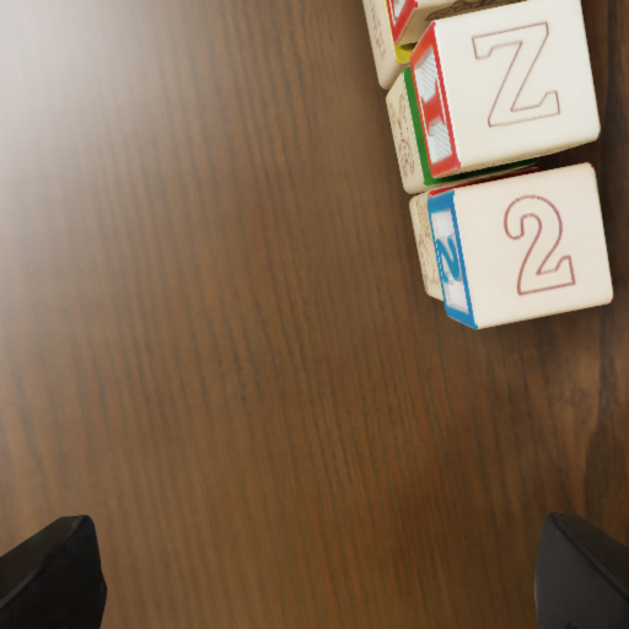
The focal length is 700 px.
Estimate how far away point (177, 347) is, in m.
0.206
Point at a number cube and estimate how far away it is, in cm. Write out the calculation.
Position in the image: (505, 259)
Edge pixels: (437, 264), (604, 232)
Size in the image = sqrt((604 - 437)**2 + (264 - 232)**2) = 170 px
Physical size ~ 3.8 cm
Depth = focal length * physical size / size in the image = 700 * 3.8 / 170 = 15.6 cm
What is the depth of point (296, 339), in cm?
20.7
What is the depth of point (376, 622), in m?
0.217
